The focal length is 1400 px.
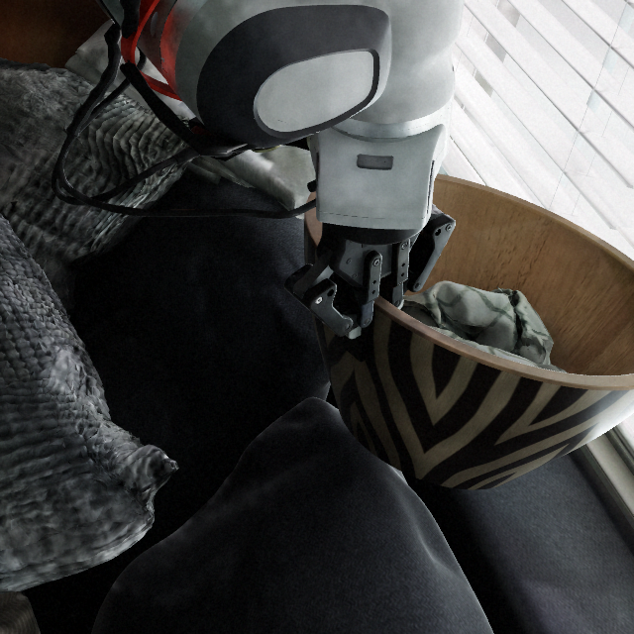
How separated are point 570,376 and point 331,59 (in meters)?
0.322

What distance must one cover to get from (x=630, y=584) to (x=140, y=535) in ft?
1.317

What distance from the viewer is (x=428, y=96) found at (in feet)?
2.638

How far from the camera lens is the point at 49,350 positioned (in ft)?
3.589

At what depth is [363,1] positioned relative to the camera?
73.8 cm

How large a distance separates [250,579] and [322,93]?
46.0 cm

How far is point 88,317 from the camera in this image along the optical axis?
5.009ft

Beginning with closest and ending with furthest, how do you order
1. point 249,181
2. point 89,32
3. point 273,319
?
point 273,319 → point 249,181 → point 89,32

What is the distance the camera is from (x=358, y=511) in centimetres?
109.3

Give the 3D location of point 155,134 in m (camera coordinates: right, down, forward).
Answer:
(-0.160, -0.181, 1.385)

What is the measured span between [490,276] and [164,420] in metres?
0.378

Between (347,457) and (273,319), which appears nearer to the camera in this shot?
(347,457)

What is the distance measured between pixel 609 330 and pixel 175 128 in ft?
1.679

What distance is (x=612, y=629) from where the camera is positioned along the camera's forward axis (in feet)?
3.549

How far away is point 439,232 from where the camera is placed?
3.118 ft

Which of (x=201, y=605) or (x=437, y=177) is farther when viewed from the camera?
(x=437, y=177)

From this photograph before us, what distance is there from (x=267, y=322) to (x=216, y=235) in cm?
14.9

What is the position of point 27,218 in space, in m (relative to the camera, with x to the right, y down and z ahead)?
(-0.294, -0.100, 1.424)

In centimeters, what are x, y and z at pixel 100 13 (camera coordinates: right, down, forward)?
(-36.0, -50.5, 232.9)

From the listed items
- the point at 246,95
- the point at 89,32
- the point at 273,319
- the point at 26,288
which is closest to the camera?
the point at 246,95

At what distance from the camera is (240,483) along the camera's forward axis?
1.193 metres

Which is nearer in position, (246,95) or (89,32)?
(246,95)

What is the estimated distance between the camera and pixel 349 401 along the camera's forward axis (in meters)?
1.050
